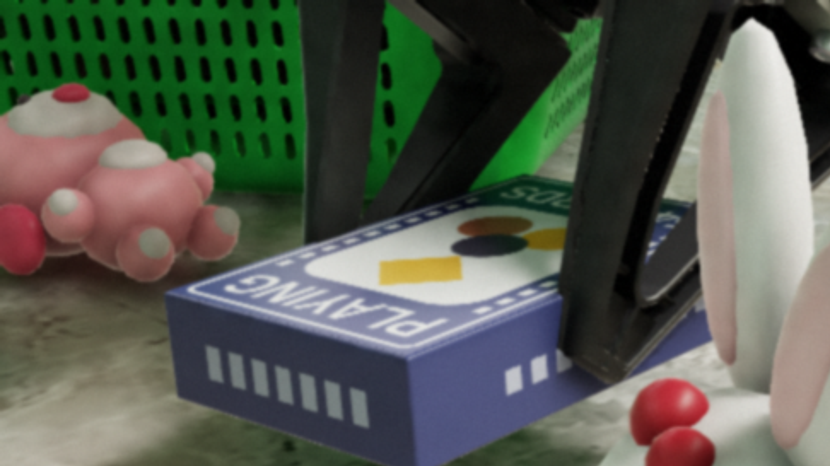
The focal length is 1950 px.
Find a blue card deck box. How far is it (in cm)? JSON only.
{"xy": [461, 371], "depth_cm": 30.1}
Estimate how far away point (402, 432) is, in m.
0.297
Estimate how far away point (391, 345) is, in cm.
29.7
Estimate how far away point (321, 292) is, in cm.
32.4
